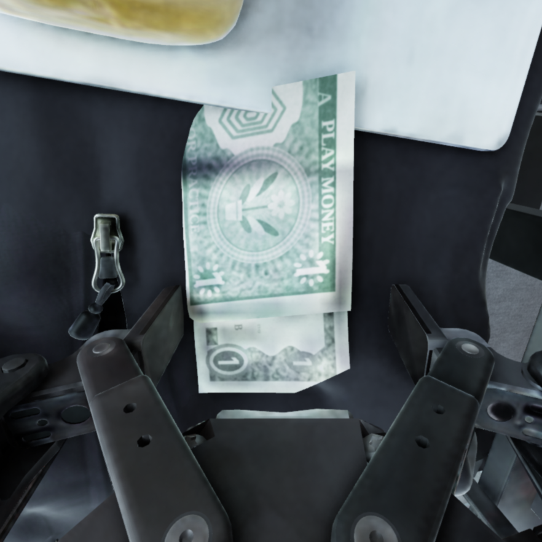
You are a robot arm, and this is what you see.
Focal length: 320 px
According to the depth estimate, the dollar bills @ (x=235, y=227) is 11.6 centimetres from the camera.
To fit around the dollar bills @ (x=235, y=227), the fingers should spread 6.3 centimetres.
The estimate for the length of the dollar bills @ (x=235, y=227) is 11.0 centimetres.
